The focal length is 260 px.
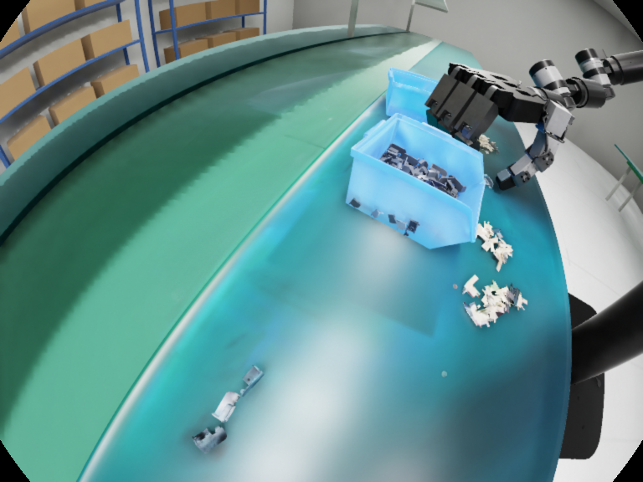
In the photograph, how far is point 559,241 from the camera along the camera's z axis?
135.7 centimetres

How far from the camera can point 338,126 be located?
403 millimetres

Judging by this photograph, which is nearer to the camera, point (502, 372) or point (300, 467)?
point (300, 467)

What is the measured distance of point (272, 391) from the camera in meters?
0.15

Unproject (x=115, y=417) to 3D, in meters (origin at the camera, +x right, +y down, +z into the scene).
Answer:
(-0.152, 0.130, 0.117)

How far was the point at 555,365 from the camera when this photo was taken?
0.17 m

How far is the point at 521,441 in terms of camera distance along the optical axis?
0.413ft

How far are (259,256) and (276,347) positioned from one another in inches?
3.20

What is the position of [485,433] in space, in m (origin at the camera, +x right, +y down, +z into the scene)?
(0.128, 0.151, 0.135)

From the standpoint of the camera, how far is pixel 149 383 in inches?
5.58

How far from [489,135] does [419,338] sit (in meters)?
0.50

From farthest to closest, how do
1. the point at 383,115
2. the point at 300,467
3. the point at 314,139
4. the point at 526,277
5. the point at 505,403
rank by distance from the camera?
1. the point at 383,115
2. the point at 314,139
3. the point at 526,277
4. the point at 505,403
5. the point at 300,467

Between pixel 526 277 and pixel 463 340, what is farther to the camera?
pixel 526 277

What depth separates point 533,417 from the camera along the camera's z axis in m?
0.14

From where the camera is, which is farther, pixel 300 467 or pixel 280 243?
pixel 280 243

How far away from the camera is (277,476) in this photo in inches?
4.63

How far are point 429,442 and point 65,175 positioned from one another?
0.61m

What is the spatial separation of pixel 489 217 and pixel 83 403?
0.48 meters

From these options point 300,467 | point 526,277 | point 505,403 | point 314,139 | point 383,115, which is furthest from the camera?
point 383,115

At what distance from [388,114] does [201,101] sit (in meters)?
0.38

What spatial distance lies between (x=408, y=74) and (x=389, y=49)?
0.86m

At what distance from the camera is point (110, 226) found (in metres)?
0.24

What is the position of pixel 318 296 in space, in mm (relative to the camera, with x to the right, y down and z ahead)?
(-2, 44, 203)
